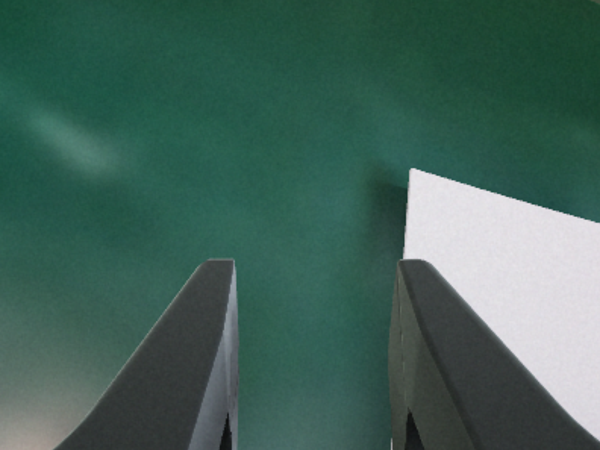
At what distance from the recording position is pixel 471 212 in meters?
0.19

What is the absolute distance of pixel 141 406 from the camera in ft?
0.21

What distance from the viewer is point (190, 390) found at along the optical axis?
0.07 m

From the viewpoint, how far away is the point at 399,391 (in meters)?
0.09

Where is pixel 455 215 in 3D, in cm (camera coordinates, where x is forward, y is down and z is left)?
(19.0, -0.2, -3.1)

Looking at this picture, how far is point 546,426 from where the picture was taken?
61 millimetres

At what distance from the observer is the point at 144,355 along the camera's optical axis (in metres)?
0.07

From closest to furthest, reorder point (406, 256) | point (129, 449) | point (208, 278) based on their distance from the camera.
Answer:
1. point (129, 449)
2. point (208, 278)
3. point (406, 256)

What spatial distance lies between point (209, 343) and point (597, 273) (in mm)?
140

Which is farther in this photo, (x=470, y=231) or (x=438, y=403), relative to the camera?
(x=470, y=231)

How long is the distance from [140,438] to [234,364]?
33mm

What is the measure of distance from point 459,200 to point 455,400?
0.13 meters

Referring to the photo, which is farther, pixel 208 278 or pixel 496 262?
pixel 496 262

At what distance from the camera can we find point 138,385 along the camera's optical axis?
0.07 metres

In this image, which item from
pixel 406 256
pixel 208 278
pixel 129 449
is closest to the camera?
pixel 129 449

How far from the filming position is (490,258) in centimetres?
18.9

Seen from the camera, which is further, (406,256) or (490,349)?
(406,256)

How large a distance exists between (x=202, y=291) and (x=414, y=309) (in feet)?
0.06

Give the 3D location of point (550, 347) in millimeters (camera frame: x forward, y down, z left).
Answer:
(186, 24, -48)

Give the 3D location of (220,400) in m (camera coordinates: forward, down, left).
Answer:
(0.076, 0.014, 0.006)

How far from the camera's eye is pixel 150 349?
0.235ft

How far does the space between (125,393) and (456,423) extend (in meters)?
0.02
